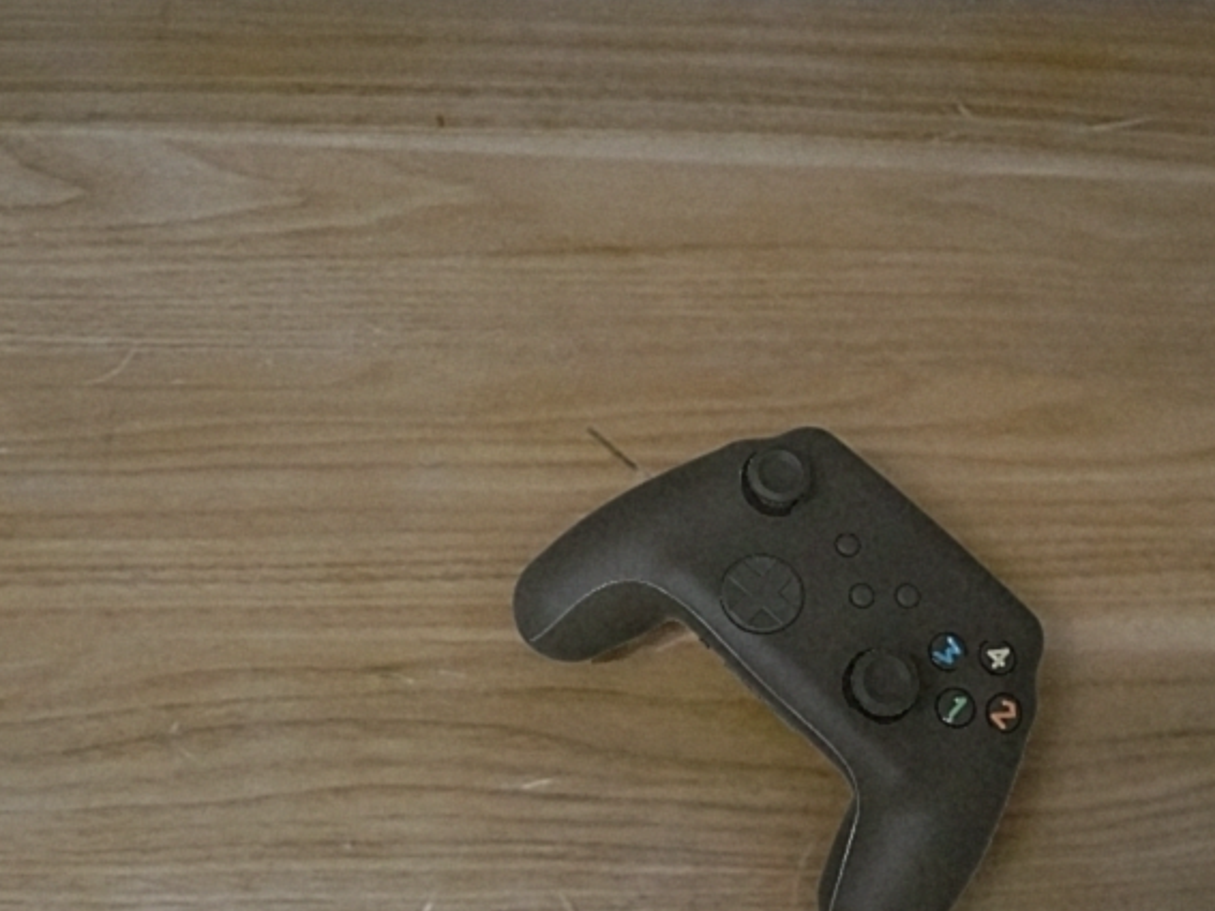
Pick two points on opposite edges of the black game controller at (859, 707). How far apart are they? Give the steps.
Physical size ≈ 13.9 cm
Endpoints: (636, 484), (991, 839)
Size in the image = √((991 − 636)² + (839 − 484)²) = 502 px
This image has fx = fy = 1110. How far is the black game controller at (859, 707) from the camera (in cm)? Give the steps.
Depth = focal length × physical size / size in the image = 1110 × 13.9 / 502 = 30.7 cm
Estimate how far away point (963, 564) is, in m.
0.315
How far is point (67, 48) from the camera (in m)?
0.391
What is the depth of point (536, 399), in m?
0.366
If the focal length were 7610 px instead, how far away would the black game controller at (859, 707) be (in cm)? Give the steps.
Depth = focal length × physical size / size in the image = 7610 × 13.9 / 502 = 210.7 cm
